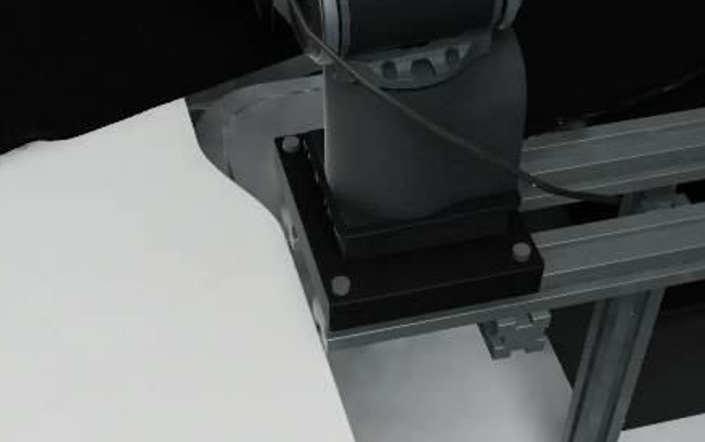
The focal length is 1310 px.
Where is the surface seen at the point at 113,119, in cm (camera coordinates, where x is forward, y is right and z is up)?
(80.6, -14.8, 6.3)

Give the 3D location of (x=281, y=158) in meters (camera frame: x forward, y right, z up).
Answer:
(0.706, -0.038, 0.034)

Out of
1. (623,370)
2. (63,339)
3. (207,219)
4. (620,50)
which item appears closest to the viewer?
(63,339)

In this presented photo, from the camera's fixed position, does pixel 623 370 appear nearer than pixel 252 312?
No

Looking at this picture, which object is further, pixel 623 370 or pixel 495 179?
pixel 623 370

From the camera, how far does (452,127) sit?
2.009 feet

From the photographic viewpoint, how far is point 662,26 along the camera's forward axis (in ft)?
2.854

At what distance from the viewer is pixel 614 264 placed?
0.692 meters

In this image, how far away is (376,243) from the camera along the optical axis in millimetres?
653

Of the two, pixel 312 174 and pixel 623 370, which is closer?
pixel 312 174

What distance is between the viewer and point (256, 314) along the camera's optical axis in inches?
27.80

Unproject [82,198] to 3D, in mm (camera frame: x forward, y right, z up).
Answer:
(761, -158, 13)

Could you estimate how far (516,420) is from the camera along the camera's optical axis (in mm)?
1151

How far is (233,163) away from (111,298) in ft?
2.160

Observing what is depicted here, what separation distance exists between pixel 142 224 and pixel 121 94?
0.373 ft

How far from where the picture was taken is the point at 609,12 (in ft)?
2.884

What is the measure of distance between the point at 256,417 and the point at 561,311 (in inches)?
21.78

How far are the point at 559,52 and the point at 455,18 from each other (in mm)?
292

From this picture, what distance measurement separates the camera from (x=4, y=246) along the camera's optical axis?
73.3 centimetres

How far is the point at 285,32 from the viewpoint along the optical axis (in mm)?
871

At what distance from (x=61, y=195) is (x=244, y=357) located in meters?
0.162

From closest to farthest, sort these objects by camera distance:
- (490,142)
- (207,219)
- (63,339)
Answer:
(490,142) < (63,339) < (207,219)
